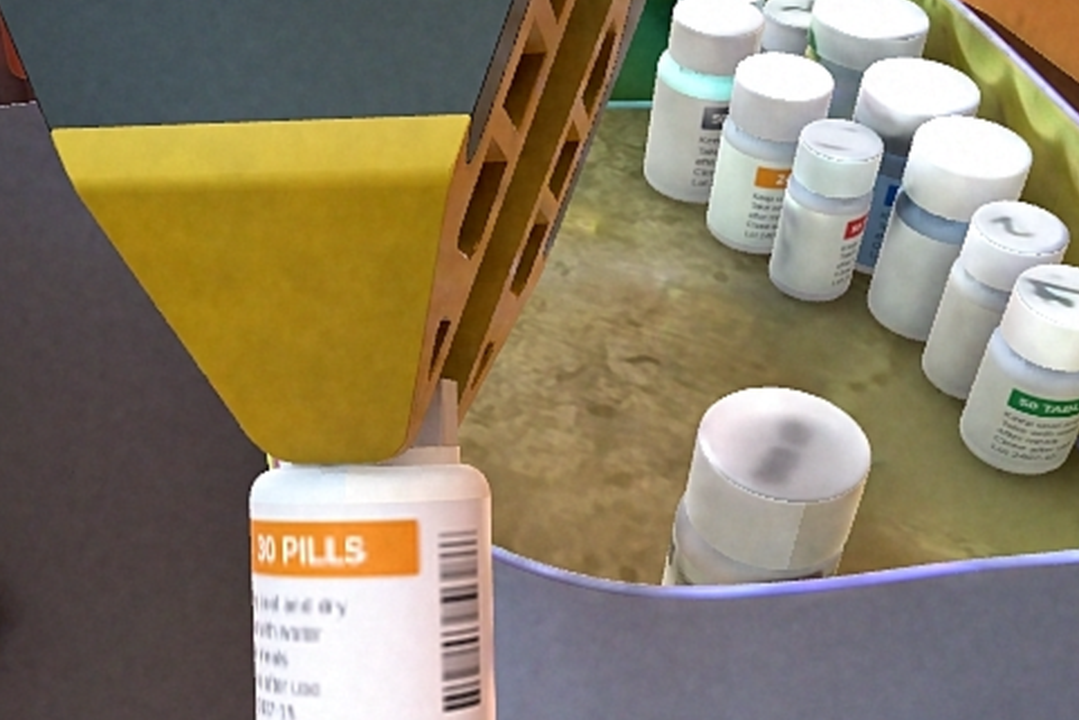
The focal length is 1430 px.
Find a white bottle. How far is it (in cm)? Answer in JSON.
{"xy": [393, 696], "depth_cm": 14.3}
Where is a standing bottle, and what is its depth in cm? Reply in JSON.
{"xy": [1057, 310], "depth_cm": 34.7}
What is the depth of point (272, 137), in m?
0.12
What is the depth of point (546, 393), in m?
0.39
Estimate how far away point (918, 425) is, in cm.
38.9
